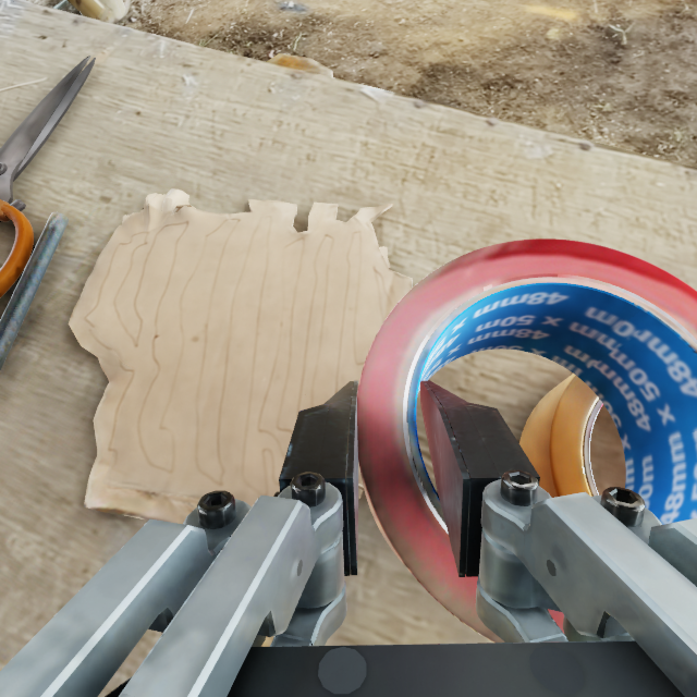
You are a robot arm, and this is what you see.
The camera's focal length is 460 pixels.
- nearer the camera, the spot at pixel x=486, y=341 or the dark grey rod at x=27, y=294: The spot at pixel x=486, y=341.
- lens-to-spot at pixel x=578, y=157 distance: 27.3 cm.
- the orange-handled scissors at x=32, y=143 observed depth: 28.6 cm.
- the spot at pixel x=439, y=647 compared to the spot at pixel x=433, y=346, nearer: The spot at pixel x=439, y=647.
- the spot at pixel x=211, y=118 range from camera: 29.6 cm.
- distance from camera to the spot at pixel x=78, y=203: 27.5 cm.
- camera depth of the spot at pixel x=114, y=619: 4.3 cm.
